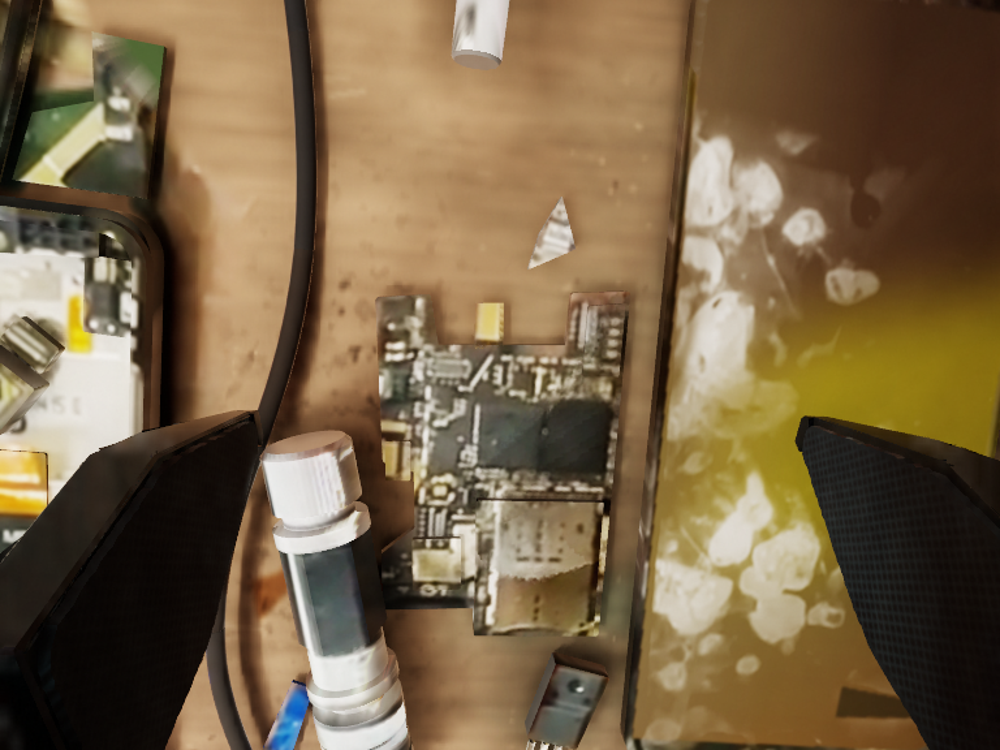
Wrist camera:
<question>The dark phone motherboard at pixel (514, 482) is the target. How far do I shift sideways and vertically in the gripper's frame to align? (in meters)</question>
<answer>0.002 m left and 0.025 m down</answer>
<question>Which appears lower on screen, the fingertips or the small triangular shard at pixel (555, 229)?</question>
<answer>The fingertips</answer>
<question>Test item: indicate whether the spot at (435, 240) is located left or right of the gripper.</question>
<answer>Left</answer>
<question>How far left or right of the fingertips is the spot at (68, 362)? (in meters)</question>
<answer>0.079 m left</answer>
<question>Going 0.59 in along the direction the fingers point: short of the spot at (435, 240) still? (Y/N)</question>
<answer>Y</answer>
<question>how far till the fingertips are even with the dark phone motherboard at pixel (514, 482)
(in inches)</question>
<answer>About 0.7 in</answer>
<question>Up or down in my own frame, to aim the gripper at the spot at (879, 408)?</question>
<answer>Down</answer>
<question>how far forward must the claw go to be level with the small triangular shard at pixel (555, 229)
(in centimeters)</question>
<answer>About 3.5 cm</answer>
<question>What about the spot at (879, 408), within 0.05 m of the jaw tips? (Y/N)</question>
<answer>N</answer>
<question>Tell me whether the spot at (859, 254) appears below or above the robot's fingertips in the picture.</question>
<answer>Above</answer>
